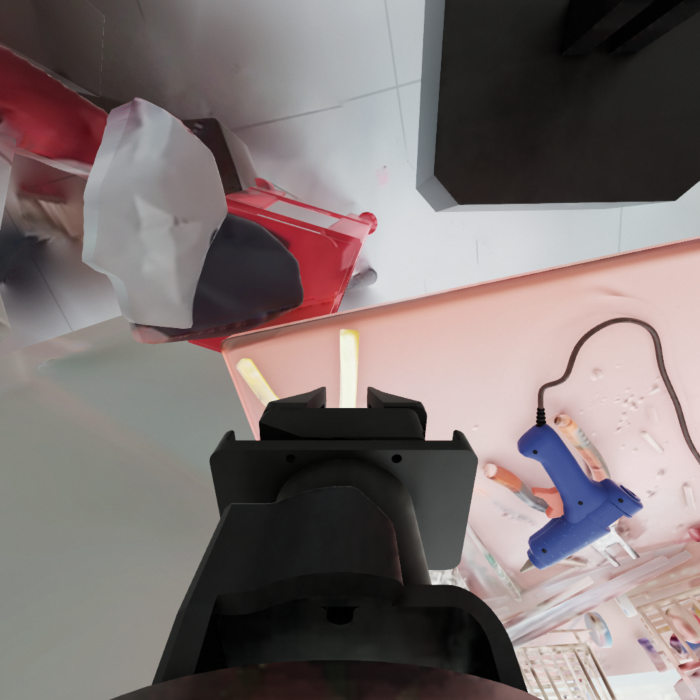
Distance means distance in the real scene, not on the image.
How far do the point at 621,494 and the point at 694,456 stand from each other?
94mm

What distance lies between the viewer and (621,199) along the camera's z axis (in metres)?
0.69

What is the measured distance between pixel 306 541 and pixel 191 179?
0.41 m

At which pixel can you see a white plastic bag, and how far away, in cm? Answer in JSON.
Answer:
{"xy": [154, 275], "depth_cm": 37.4}

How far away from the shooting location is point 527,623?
0.34 meters

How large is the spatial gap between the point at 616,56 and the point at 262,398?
0.92 m

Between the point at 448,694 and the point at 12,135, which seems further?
the point at 12,135

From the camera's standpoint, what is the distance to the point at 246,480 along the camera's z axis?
0.12 meters

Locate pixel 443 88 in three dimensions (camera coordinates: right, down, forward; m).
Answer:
(0.189, -0.528, 0.627)

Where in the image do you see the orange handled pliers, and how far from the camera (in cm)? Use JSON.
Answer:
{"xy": [597, 459], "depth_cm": 27.8}

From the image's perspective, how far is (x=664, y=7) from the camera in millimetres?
497

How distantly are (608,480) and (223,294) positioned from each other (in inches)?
18.85

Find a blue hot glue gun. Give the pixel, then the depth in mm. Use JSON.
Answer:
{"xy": [573, 523], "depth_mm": 276}

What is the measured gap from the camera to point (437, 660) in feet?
0.26

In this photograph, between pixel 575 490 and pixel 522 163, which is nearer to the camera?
pixel 575 490

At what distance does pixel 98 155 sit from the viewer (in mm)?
382

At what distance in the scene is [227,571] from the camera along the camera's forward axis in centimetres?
7.8

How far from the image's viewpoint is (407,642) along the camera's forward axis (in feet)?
0.25

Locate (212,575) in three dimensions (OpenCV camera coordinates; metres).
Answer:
(-0.034, 0.056, 0.077)

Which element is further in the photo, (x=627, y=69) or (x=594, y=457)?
(x=627, y=69)
